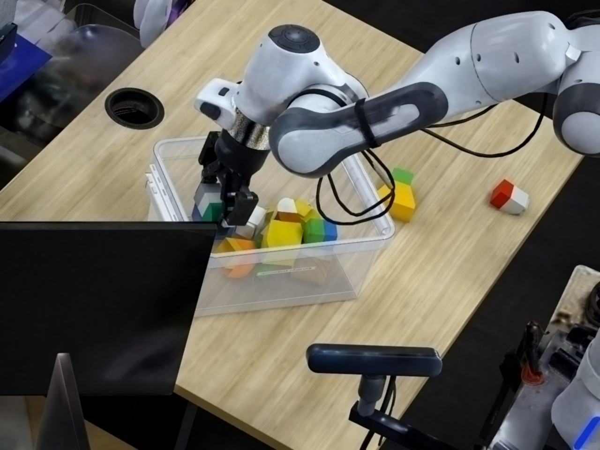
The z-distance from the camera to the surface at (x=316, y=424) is 3.24 m.
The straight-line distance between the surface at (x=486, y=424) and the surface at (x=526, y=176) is 0.40 m.
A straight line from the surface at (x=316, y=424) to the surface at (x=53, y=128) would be 1.03 m long.
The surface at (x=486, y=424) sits 3.69 m from the camera.
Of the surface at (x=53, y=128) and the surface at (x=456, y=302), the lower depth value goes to the surface at (x=456, y=302).
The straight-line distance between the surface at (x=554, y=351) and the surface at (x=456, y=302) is 0.20 m.
